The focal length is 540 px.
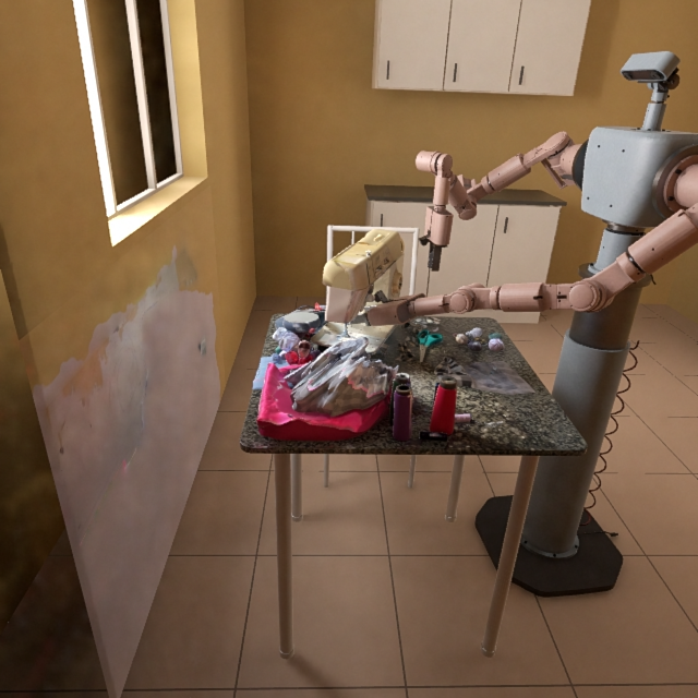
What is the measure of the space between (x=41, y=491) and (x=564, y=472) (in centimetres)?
166.8

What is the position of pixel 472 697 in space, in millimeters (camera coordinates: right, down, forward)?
(325, 915, 1412)

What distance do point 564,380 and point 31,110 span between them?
4.753ft

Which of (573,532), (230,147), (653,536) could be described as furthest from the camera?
(230,147)

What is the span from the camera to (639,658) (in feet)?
5.01

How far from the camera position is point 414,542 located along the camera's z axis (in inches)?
74.54

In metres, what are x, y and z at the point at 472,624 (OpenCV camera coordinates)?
(0.370, 0.824, 1.607)

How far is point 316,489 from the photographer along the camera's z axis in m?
2.13

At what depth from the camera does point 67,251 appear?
3.482 feet

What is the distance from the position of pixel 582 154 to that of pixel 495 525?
4.157 feet

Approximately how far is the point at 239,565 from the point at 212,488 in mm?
417

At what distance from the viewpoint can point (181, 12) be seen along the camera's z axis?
207.2cm

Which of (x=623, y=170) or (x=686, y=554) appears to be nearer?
(x=623, y=170)

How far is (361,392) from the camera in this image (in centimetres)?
111.8

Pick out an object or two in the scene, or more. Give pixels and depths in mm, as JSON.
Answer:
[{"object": "red thread cone", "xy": [443, 407], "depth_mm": 1106}, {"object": "purple thread cone", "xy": [401, 406], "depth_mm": 1083}, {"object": "chair", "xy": [416, 242], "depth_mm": 2125}, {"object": "crumpled grey checkered cloth", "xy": [343, 386], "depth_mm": 1107}, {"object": "pink cloth", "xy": [276, 414], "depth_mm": 1110}]

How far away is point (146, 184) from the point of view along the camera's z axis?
8.829 feet

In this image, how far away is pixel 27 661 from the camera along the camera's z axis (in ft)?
4.79

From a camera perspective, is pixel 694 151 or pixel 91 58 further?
pixel 91 58
